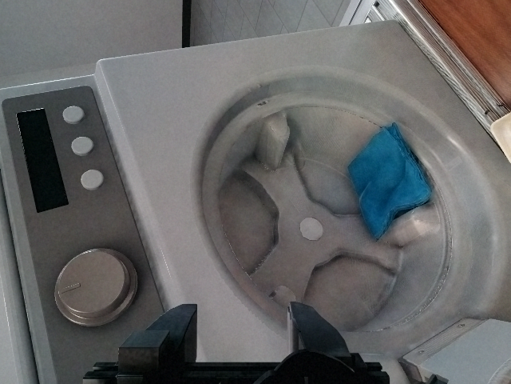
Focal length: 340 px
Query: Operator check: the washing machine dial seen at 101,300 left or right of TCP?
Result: Left
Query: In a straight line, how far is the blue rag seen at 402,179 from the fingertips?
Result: Around 289 mm
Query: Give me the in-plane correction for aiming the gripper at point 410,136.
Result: Right: 173 mm, then up: 122 mm
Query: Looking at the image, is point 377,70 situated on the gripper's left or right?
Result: Right
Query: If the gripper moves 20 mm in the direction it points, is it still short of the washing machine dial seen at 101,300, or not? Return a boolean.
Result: True
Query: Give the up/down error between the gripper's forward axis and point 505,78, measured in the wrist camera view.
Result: Up: 182 mm
